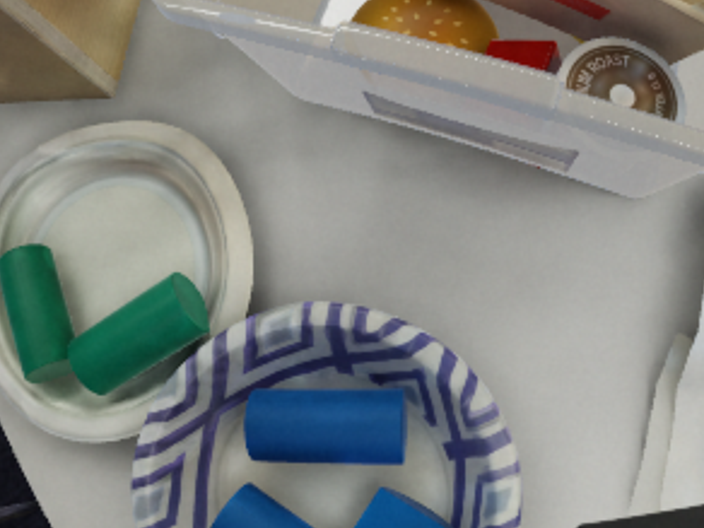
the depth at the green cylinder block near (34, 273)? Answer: 10.8 inches.
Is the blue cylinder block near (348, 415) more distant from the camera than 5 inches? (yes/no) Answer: Yes.
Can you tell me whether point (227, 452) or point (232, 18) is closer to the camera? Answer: Point (232, 18).
